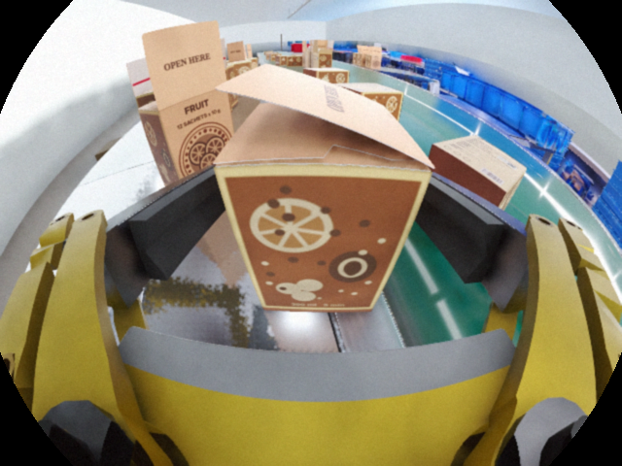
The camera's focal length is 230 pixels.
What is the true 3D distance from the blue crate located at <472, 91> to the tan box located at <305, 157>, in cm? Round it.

108 cm

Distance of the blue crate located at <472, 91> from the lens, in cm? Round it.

67 cm

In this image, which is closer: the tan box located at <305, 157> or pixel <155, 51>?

The tan box located at <305, 157>

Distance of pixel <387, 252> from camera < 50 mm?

No

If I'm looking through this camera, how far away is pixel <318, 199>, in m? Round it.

0.07 m

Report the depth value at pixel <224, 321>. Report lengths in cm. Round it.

13 cm

